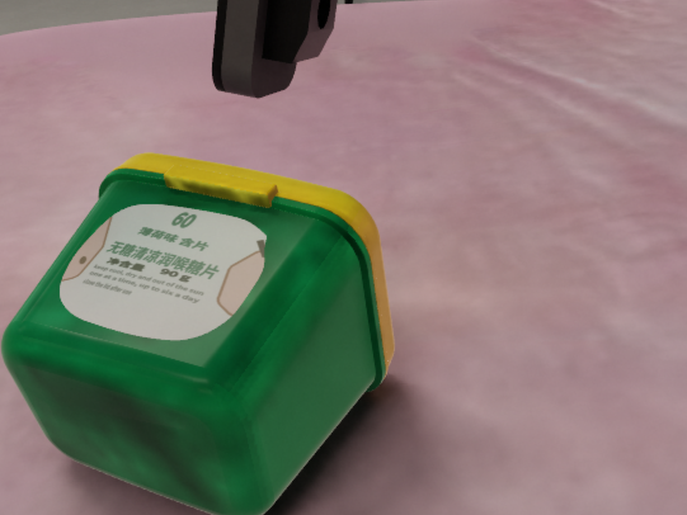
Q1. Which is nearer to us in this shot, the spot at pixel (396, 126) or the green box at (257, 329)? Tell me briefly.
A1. the green box at (257, 329)

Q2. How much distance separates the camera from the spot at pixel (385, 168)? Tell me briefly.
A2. About 40.5 cm.

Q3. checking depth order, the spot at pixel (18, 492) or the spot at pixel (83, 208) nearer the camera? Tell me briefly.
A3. The spot at pixel (18, 492).

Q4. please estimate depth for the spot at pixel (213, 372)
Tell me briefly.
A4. About 19.6 cm.

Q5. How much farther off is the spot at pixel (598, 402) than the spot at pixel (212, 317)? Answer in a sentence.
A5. It's 5.6 cm farther away.

